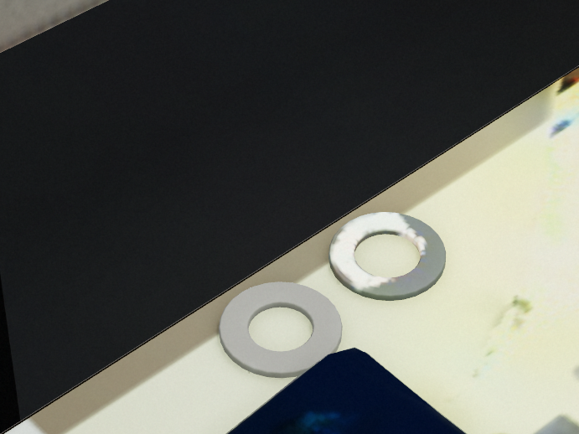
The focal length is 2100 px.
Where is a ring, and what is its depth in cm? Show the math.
Position in the image: (421, 273)
Edges: (328, 256), (445, 256)
Span in pixels = 445 − 328 = 117 px
True span ≈ 5.7 cm
Depth = focal length × true span ÷ span in pixels = 2100 × 5.7 ÷ 117 = 102.3 cm
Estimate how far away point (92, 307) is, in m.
2.021
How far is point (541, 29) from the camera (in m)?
2.304
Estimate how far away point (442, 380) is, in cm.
97.1
